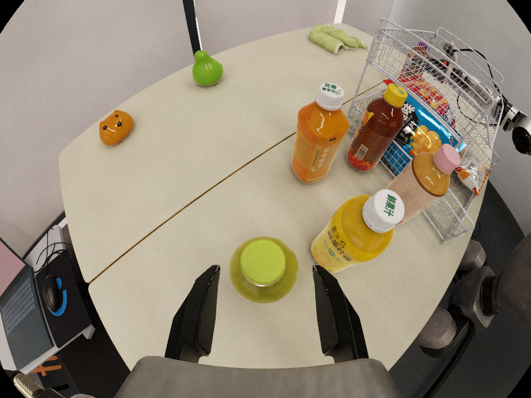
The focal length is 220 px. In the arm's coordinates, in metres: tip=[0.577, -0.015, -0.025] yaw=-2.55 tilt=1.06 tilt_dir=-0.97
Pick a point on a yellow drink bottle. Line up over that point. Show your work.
Yellow drink bottle: pixel (345, 246)
Going straight down, the gripper lands at: (266, 266)
Error right in the image ≈ 0.069 m
Error up in the image ≈ 0.021 m
Image right, in the arm's axes = (cos(yaw), sin(yaw)) = (cos(-2.55), sin(-2.55)) = (-0.830, -0.558)
Image up, in the arm's axes = (-sin(yaw), cos(yaw)) = (0.558, -0.830)
Move = error right × image right + error up × image up = 0.069 × (-0.830, -0.558) + 0.021 × (0.558, -0.830) = (-0.046, -0.056) m
Target = tip + move = (0.577, -0.015) + (-0.046, -0.056) = (0.531, -0.071) m
Length of the move = √((-0.046)² + (-0.056)²) = 0.072 m
Lined up before moving (within 0.02 m)? 0.072 ≥ 0.02, so no
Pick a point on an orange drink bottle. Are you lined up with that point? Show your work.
Orange drink bottle: pixel (314, 121)
Going straight down, the gripper lands at: (266, 266)
Error right in the image ≈ 0.054 m
Error up in the image ≈ 0.161 m
Image right, in the arm's axes = (cos(yaw), sin(yaw)) = (cos(-2.55), sin(-2.55)) = (-0.830, -0.558)
Image up, in the arm's axes = (-sin(yaw), cos(yaw)) = (0.558, -0.830)
Move = error right × image right + error up × image up = 0.054 × (-0.830, -0.558) + 0.161 × (0.558, -0.830) = (0.045, -0.164) m
Target = tip + move = (0.577, -0.015) + (0.045, -0.164) = (0.622, -0.179) m
Length of the move = √(0.045² + (-0.164)²) = 0.170 m
Lined up (within 0.02 m)? 0.170 ≥ 0.02, so no
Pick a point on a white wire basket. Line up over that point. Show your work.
White wire basket: pixel (421, 102)
Going straight down, the gripper lands at: (266, 266)
Error right in the image ≈ 0.208 m
Error up in the image ≈ 0.194 m
Image right, in the arm's axes = (cos(yaw), sin(yaw)) = (cos(-2.55), sin(-2.55)) = (-0.830, -0.558)
Image up, in the arm's axes = (-sin(yaw), cos(yaw)) = (0.558, -0.830)
Move = error right × image right + error up × image up = 0.208 × (-0.830, -0.558) + 0.194 × (0.558, -0.830) = (-0.064, -0.277) m
Target = tip + move = (0.577, -0.015) + (-0.064, -0.277) = (0.513, -0.292) m
Length of the move = √((-0.064)² + (-0.277)²) = 0.284 m
Lined up before moving (within 0.02 m)? 0.284 ≥ 0.02, so no
